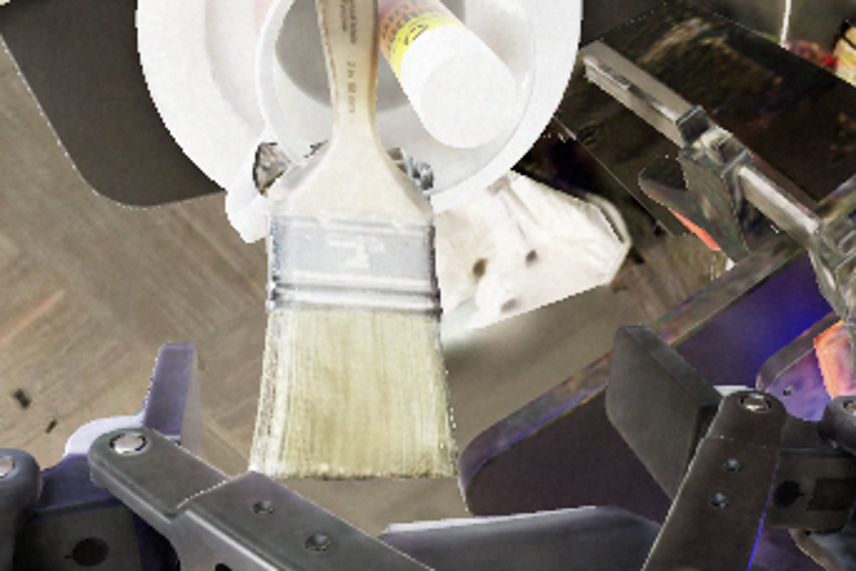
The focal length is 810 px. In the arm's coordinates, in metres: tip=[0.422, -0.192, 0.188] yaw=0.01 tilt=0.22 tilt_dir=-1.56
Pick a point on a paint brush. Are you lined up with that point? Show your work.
Paint brush: pixel (326, 266)
Going straight down, the gripper lands at: (347, 161)
Gap right in the image: about -0.008 m
Gap up in the image: about -0.024 m
Image right, in the arm's axes = (cos(yaw), sin(yaw)) = (cos(0.01), sin(0.01)) = (1.000, 0.010)
Image up, in the arm's axes = (-sin(yaw), cos(yaw)) = (-0.010, 1.000)
Move = gap right * image right + gap up * image up = -0.008 * (1.000, 0.010) + (-0.024) * (-0.010, 1.000) = (-0.008, -0.024) m
Target = tip + move = (0.422, -0.192) + (-0.008, -0.024) = (0.414, -0.216) m
Length of the move = sqrt((-0.008)^2 + (-0.024)^2) = 0.025 m
Lined up (within 0.02 m)? 0.025 >= 0.02, so no
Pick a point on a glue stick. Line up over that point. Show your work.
Glue stick: pixel (409, 8)
Going straight down, the gripper lands at: (347, 161)
Gap right in the image: about 0.025 m
Gap up in the image: about 0.044 m
Image right, in the arm's axes = (cos(yaw), sin(yaw)) = (cos(0.01), sin(0.01)) = (1.000, 0.010)
Image up, in the arm's axes = (-sin(yaw), cos(yaw)) = (-0.010, 1.000)
Move = gap right * image right + gap up * image up = 0.025 * (1.000, 0.010) + 0.044 * (-0.010, 1.000) = (0.025, 0.044) m
Target = tip + move = (0.422, -0.192) + (0.025, 0.044) = (0.447, -0.148) m
Length of the move = sqrt(0.025^2 + 0.044^2) = 0.051 m
Lined up already (within 0.02 m)? 0.051 >= 0.02, so no
